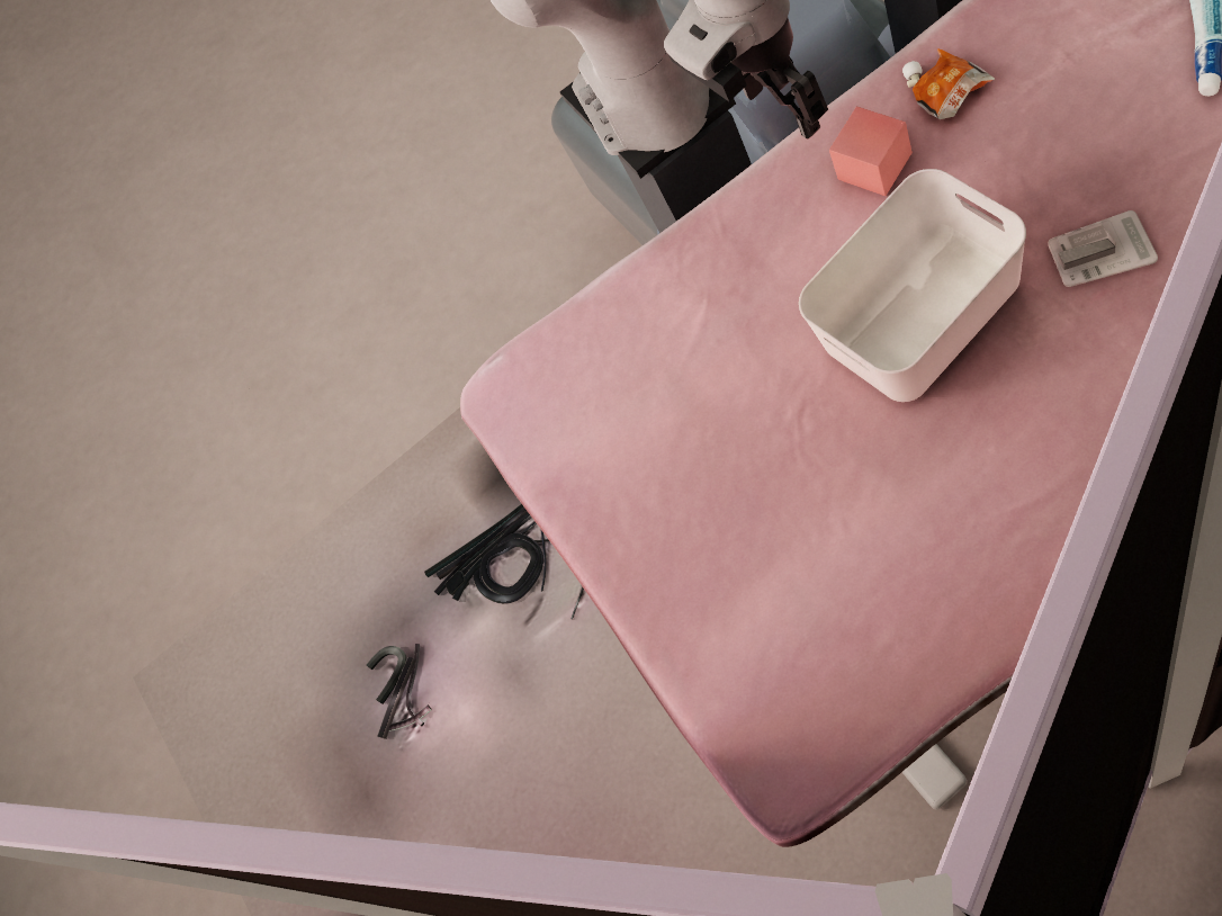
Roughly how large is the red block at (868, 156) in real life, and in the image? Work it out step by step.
Actual span ≈ 9.6 cm
Edge pixels: (858, 186), (883, 114)
Span in pixels = √((883 − 858)² + (186 − 114)²) = 76 px
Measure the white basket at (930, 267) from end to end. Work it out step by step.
Actual span ≈ 25.7 cm
Edge pixels: (842, 363), (991, 198)
Span in pixels = √((991 − 842)² + (363 − 198)²) = 222 px
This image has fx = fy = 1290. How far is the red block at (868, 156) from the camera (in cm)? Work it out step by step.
Depth = focal length × actual span / span in pixels = 1290 × 9.6 / 76 = 162.9 cm
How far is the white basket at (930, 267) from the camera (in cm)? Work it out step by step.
Depth = focal length × actual span / span in pixels = 1290 × 25.7 / 222 = 149.3 cm
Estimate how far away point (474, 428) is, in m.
1.659
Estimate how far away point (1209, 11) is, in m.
1.628
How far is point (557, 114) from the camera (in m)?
2.335
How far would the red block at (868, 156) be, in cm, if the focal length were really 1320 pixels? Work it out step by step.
Depth = focal length × actual span / span in pixels = 1320 × 9.6 / 76 = 166.7 cm
